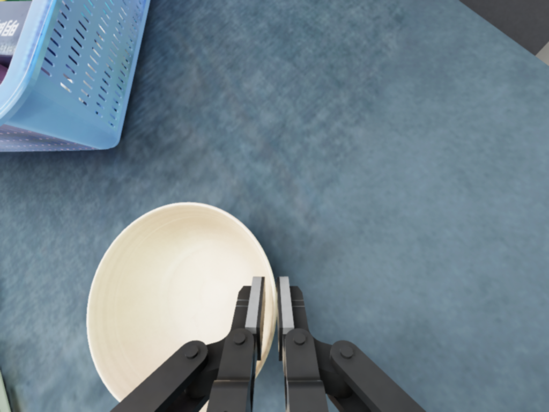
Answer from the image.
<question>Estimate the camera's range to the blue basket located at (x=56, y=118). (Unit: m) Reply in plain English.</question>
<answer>The camera is separated from the blue basket located at (x=56, y=118) by 0.185 m.</answer>
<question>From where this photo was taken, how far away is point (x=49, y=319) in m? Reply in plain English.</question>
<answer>In this image, the depth of point (x=49, y=319) is roughly 0.229 m.</answer>
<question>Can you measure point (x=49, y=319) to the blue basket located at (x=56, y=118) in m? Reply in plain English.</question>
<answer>Point (x=49, y=319) and the blue basket located at (x=56, y=118) sit about 0.173 m from each other.</answer>
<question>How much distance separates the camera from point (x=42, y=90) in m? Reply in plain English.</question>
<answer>In camera coordinates, point (x=42, y=90) has a depth of 0.170 m.</answer>
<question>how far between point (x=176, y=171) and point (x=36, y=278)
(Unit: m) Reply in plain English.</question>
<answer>The distance separating point (x=176, y=171) and point (x=36, y=278) is roughly 0.165 m.</answer>
